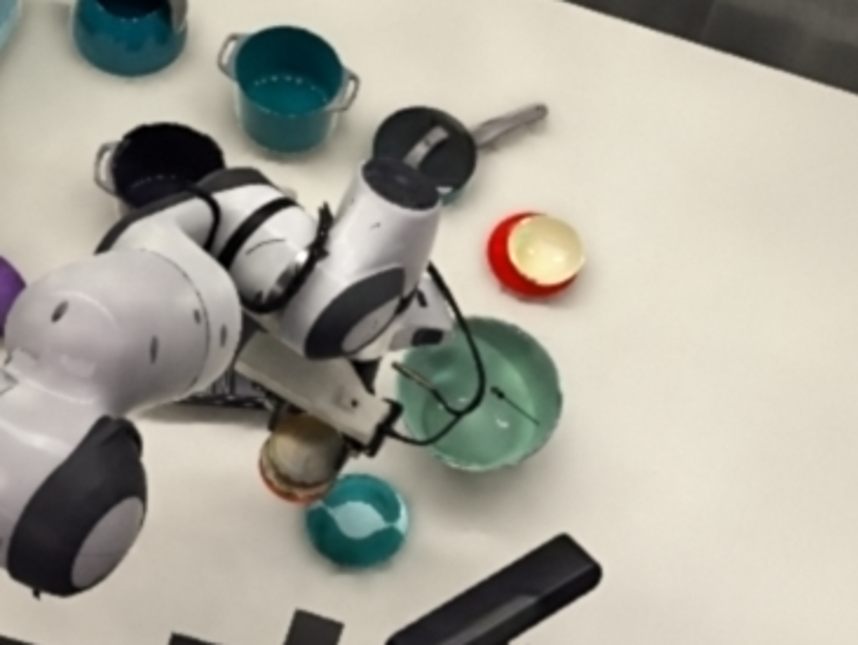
Is the teal pot more than 0.2 ft wide, edge to edge? Yep.
